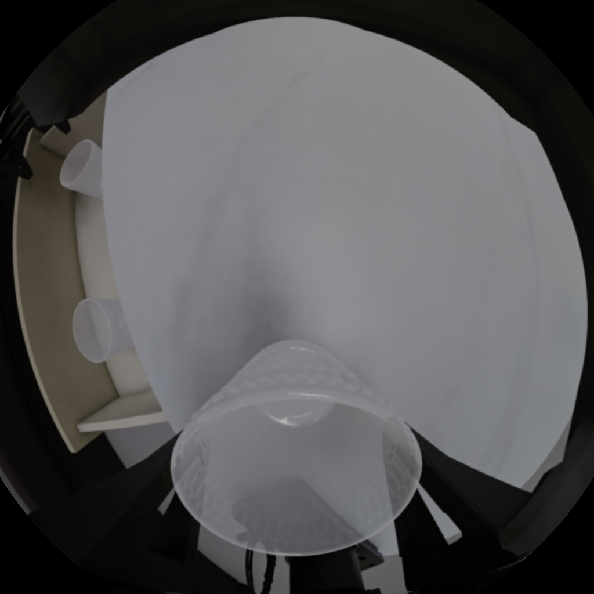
Q: camera to the clear cup @ column 259, row 489 distance pls
A: 8.4 cm
Q: The surface at column 47, row 195 or the surface at column 242, row 107, which one's closer?
A: the surface at column 242, row 107
Q: When you look at this photo, can you tell me which of the two, the surface at column 523, row 365 or the surface at column 115, row 469, is positioned farther away from the camera that took it?
A: the surface at column 115, row 469
Q: Camera distance of the surface at column 149, row 397?
A: 26.2 cm
